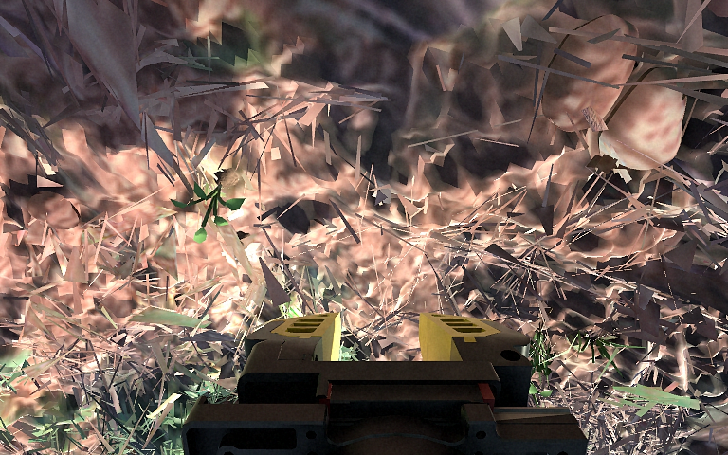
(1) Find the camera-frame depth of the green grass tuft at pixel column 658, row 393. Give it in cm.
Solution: Somewhere near 23.9 cm.
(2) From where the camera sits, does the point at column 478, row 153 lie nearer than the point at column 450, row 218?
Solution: Yep
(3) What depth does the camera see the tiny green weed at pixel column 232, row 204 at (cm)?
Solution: Maybe 19.9 cm.
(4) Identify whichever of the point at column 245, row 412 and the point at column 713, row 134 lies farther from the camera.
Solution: The point at column 713, row 134, by depth.
